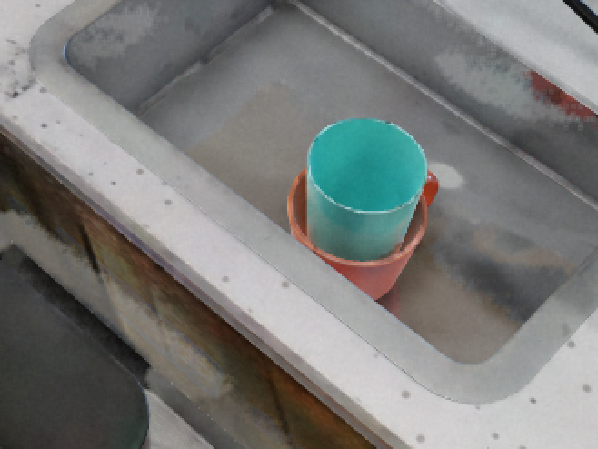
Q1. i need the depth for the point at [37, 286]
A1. around 673 mm

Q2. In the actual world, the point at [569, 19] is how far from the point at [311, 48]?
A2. around 317 mm

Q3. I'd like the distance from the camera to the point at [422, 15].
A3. around 656 mm

